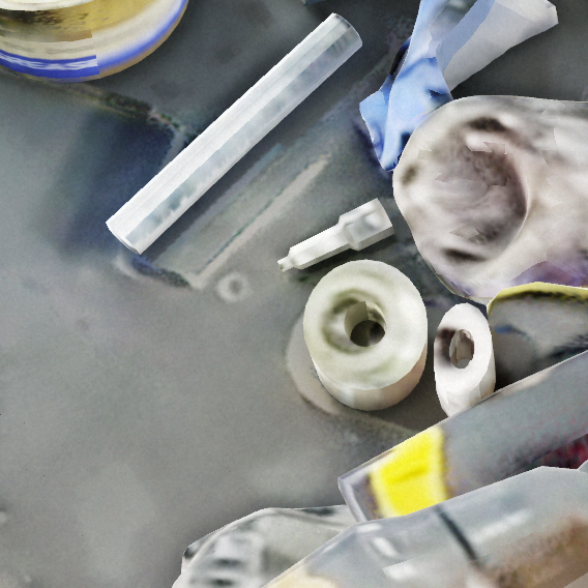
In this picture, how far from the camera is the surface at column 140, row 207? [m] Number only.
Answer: 1.074
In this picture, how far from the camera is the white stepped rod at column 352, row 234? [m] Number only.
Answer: 1.077
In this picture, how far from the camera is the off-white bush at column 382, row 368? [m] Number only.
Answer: 1.038
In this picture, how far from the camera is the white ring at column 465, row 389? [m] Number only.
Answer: 0.937
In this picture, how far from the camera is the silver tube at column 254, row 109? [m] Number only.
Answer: 1.089
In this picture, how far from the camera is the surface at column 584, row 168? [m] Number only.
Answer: 1.054
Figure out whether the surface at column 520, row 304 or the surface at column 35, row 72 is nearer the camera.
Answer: surface at column 520, row 304
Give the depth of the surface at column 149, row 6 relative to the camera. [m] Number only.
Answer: 1.078
